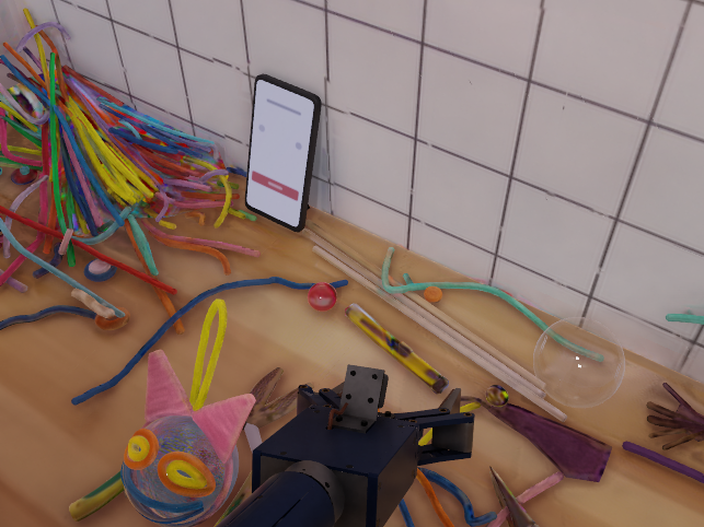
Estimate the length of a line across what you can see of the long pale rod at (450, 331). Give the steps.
Real span ≈ 18.2 cm
Edge pixels: (394, 293), (545, 397)
Apparent span = sqrt((545 - 394)^2 + (397 - 293)^2) = 183 px
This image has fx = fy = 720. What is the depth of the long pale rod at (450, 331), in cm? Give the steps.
Depth = focal length * real span / apparent span = 720 * 18.2 / 183 = 71.6 cm
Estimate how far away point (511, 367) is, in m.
0.68
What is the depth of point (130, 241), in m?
0.76
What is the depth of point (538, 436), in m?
0.62
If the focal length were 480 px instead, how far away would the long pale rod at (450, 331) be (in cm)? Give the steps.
Depth = focal length * real span / apparent span = 480 * 18.2 / 183 = 47.7 cm
